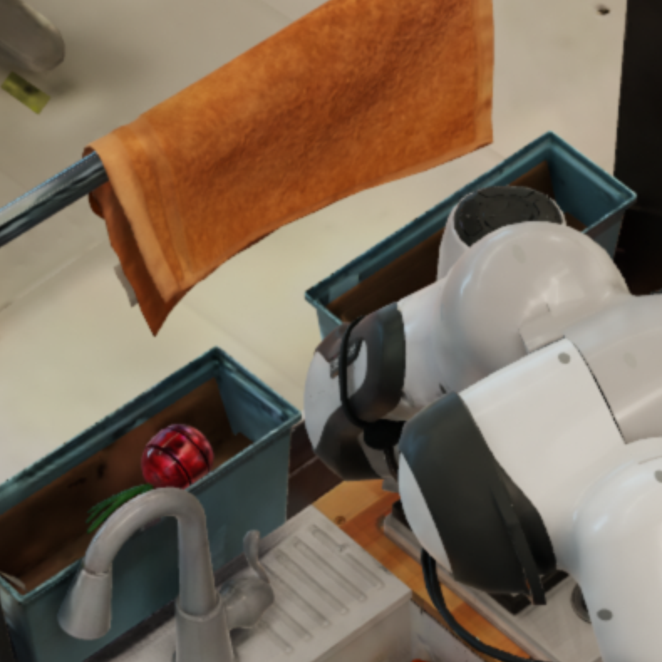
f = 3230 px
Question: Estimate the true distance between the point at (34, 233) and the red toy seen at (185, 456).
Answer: Roughly 1.26 m

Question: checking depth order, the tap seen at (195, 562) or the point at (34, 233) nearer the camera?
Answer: The tap seen at (195, 562)

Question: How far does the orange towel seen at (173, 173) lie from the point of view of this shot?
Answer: Roughly 2.07 m

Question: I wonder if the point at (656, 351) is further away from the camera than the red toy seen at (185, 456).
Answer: No

